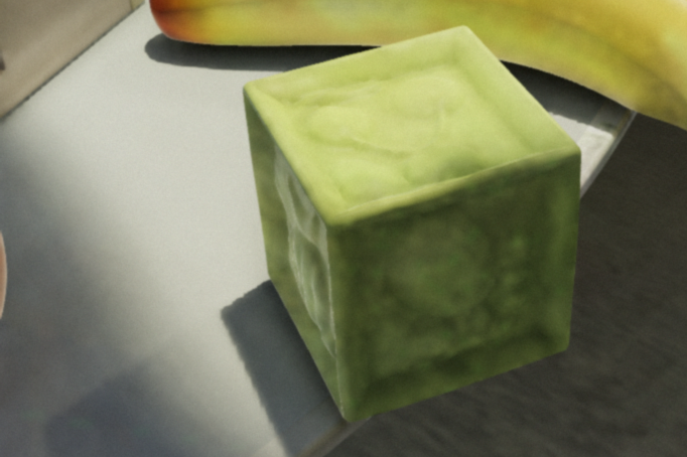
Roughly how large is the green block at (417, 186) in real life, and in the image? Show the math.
Physical span ≈ 7.6 cm
Opposite edges: (380, 47), (470, 384)
Span in pixels = √((470 - 380)² + (384 - 47)²) = 349 px
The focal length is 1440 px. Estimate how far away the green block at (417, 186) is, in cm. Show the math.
Distance from the camera = focal length × physical span / span in pixels = 1440 × 7.6 / 349 = 31.4 cm
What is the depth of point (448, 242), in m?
0.28
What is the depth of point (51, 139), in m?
0.39
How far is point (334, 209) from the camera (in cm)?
27.3
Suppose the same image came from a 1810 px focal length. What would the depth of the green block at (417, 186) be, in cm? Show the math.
Distance from the camera = focal length × physical span / span in pixels = 1810 × 7.6 / 349 = 39.4 cm
